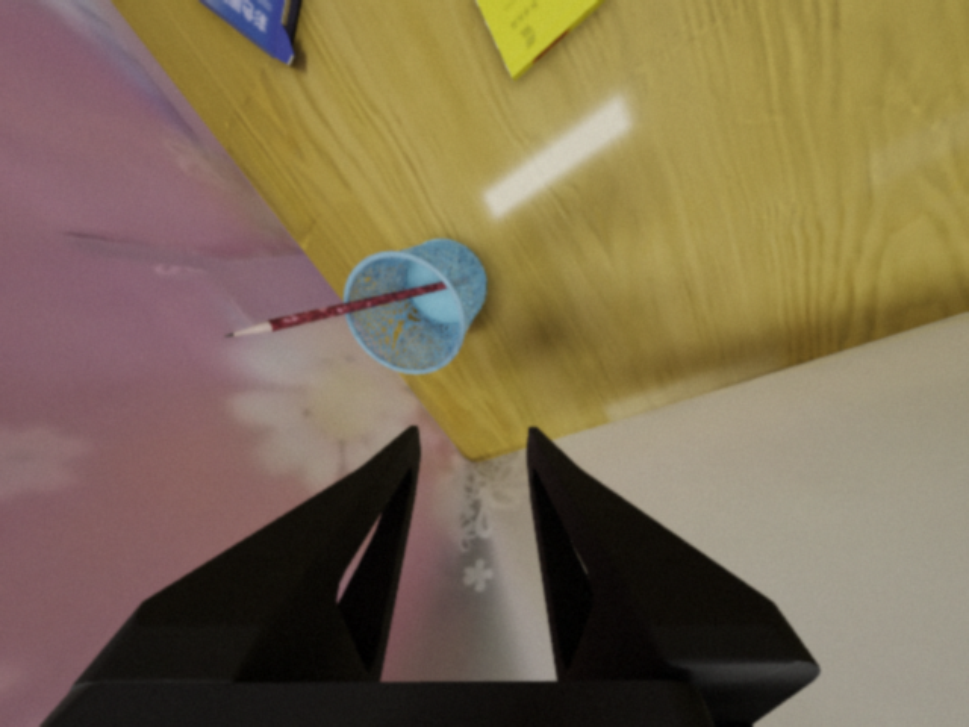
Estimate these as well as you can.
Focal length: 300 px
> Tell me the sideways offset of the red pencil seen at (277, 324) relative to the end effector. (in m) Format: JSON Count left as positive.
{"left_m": 0.119}
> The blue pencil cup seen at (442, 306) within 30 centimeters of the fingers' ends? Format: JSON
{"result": true}
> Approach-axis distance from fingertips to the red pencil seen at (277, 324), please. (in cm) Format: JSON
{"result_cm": 8.5}
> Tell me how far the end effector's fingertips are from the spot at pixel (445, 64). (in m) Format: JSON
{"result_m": 0.270}
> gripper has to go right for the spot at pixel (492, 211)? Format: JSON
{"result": true}
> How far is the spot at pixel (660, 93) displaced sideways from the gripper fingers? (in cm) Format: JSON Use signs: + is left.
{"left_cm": -12.6}
